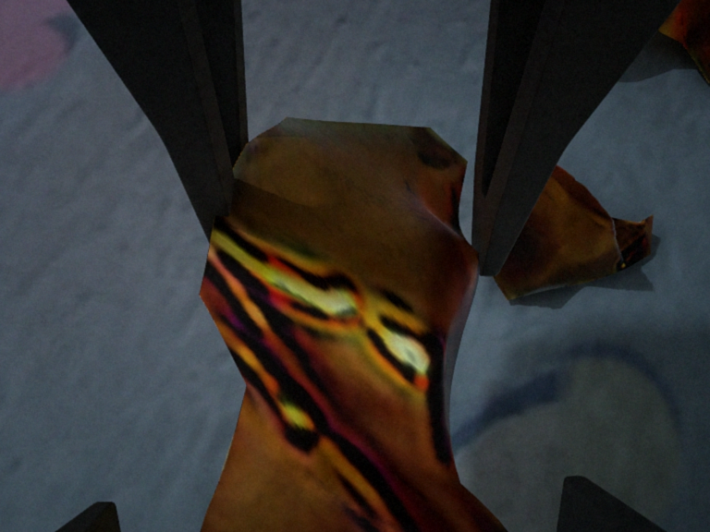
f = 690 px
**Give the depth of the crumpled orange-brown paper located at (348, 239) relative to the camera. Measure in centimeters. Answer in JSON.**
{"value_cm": 12.0}

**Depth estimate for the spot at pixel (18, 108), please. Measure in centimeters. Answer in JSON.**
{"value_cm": 24.5}

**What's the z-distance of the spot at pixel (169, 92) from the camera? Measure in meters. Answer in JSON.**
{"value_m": 0.101}

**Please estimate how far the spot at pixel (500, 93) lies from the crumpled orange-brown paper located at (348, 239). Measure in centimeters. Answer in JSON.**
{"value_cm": 4.4}

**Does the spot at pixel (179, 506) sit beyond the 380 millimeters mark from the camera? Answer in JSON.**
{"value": false}

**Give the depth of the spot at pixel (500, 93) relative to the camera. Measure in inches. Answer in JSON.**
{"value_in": 5.3}

